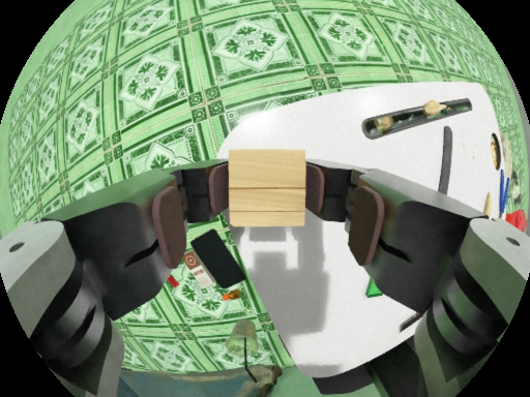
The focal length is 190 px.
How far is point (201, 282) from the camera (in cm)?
61.0
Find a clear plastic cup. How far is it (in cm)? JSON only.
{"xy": [241, 325], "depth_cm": 60.6}
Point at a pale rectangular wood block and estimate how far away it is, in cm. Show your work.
Pixel: (272, 190)
Endpoints: (267, 148), (267, 226)
Apparent span = 226 - 148 = 78 px
Real span ~ 4.8 cm
Depth = focal length * real span / apparent span = 190 * 4.8 / 78 = 11.7 cm
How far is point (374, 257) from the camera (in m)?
0.059
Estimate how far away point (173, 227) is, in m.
0.065
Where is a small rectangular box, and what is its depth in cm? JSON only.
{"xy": [205, 278], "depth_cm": 60.8}
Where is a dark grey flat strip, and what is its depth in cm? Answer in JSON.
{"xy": [448, 148], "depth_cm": 23.4}
